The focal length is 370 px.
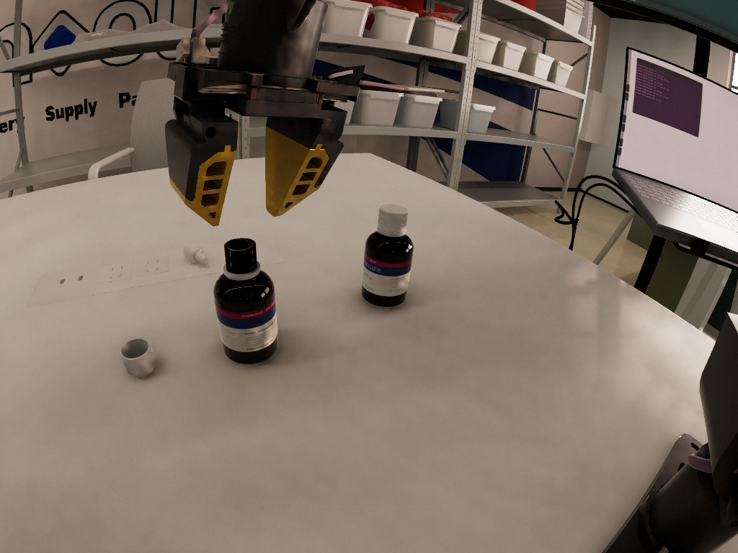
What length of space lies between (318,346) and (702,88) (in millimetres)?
780

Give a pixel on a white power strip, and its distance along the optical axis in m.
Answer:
[50,285], 0.337 m

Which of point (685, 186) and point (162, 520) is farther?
point (685, 186)

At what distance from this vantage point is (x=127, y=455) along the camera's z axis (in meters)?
0.19

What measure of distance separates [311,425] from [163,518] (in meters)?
0.12

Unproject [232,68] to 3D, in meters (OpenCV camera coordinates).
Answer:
(-0.072, -0.110, 0.166)

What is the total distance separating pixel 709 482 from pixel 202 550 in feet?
0.91

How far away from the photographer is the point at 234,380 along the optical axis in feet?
0.87

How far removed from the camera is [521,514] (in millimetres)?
182

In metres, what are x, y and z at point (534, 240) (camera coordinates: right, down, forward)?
(0.277, -0.061, 0.582)

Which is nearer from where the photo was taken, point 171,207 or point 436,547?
point 436,547

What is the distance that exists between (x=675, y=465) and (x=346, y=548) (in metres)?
0.24

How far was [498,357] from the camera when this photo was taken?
0.32m

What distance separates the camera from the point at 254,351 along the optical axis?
0.28 meters

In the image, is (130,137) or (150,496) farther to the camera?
(130,137)

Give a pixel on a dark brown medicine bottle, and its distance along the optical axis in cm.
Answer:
(245, 309), 25.5 cm

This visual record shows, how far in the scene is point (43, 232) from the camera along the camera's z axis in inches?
18.36

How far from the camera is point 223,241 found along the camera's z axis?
476mm

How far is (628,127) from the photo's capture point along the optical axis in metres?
0.51
